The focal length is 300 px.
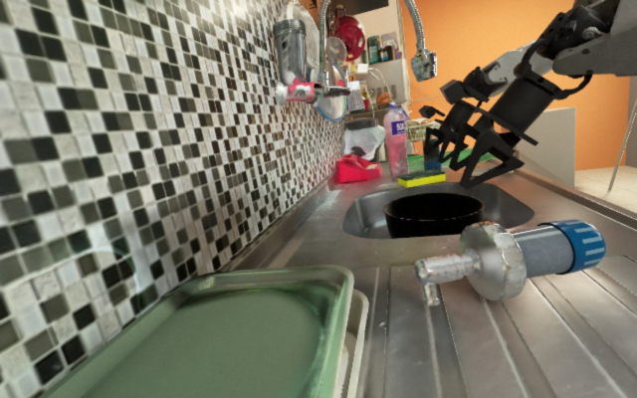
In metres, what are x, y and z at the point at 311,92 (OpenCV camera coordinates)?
(-0.016, -0.230, 0.654)

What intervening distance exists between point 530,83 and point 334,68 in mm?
720

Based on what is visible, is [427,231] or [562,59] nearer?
[562,59]

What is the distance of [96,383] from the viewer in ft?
0.703

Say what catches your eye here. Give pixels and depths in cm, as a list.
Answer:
- red soap tray (345, 174): 107.5 cm
- dark grey cylinder (293, 38): 63.3 cm
- pink bottle (399, 160): 91.3 cm

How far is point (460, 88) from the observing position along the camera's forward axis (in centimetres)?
41.9

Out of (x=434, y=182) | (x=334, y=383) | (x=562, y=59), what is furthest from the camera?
(x=434, y=182)

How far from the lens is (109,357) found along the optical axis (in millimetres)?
230

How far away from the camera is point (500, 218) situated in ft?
2.300

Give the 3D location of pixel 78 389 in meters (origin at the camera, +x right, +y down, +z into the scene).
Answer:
(-0.162, 0.128, 0.205)

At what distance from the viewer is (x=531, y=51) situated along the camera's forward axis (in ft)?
1.273

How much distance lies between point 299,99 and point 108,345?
0.557m

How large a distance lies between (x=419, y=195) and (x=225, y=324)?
0.606 m

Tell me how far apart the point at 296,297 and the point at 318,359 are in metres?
0.088

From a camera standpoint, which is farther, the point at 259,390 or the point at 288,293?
the point at 288,293

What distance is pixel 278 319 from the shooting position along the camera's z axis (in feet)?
0.836

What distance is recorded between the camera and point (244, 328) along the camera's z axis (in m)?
0.250

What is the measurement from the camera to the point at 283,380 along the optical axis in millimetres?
190
